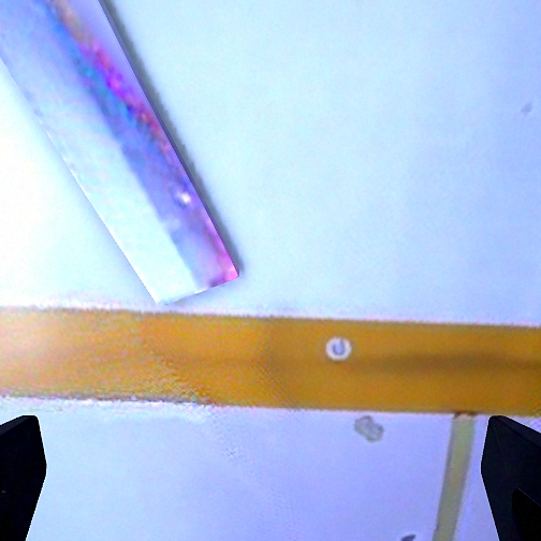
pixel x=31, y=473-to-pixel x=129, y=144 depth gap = 12.9 centimeters
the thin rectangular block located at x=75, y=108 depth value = 23.3 centimeters
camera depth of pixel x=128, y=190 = 24.6 centimeters
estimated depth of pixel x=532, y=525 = 9.8 centimeters
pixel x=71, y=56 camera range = 22.5 centimeters
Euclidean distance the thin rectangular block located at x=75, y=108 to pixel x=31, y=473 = 16.6 centimeters
